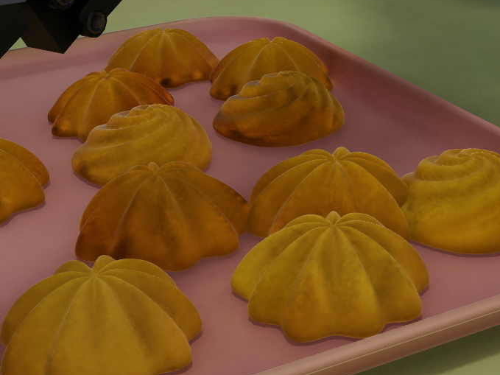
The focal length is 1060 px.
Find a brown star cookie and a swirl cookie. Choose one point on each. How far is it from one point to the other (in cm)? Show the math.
Brown star cookie: pixel (171, 237), depth ~ 25.1 cm
Swirl cookie: pixel (484, 197), depth ~ 25.3 cm
Gap across the image ~ 7.5 cm
Depth gap = 25.3 - 25.1 = 0.2 cm
Distance = sqrt(gap across the image**2 + depth gap**2) = sqrt(7.5**2 + 0.2**2) = 7.5 cm
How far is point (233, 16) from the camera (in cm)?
42.8
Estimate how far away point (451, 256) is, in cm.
25.3
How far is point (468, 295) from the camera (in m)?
0.24
